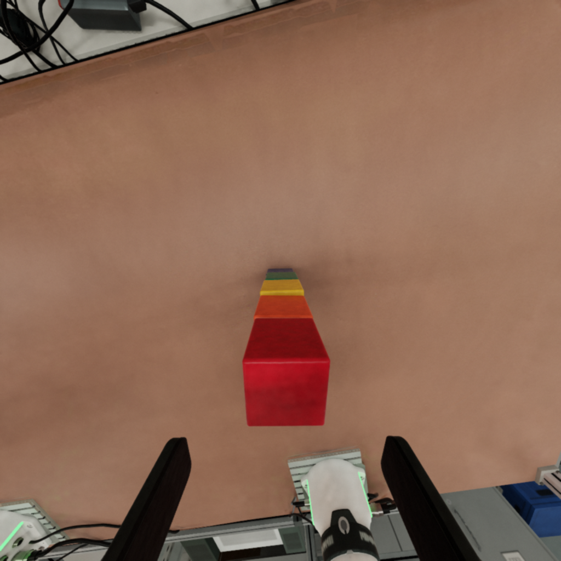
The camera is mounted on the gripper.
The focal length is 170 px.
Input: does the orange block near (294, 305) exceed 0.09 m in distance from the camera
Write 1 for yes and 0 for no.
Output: 1
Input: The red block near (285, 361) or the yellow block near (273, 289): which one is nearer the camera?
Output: I'd say the red block.
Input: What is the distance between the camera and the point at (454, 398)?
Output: It's roughly 42.7 cm from the lens.
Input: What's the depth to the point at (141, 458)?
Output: It's roughly 47.6 cm from the lens.
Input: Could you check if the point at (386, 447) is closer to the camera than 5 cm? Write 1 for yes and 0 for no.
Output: 0
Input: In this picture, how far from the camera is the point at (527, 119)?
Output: Roughly 27.5 cm.
